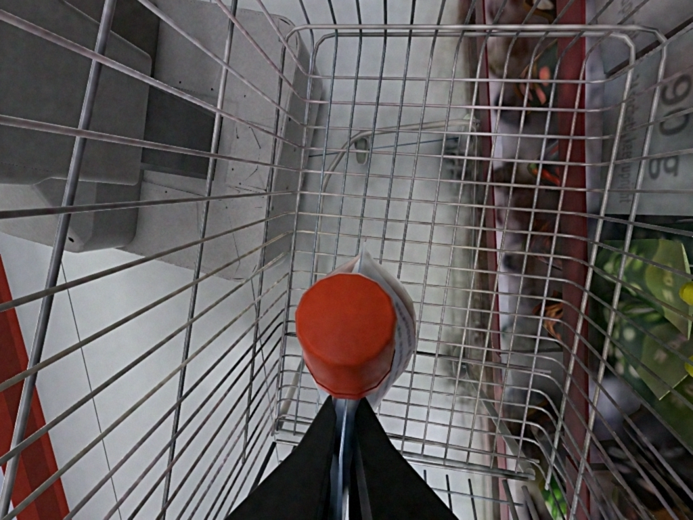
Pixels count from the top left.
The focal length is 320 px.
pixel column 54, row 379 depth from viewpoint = 1.066 metres
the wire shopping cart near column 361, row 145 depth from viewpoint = 0.739 metres
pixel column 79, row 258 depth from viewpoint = 0.980 metres
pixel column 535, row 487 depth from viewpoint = 0.738 metres
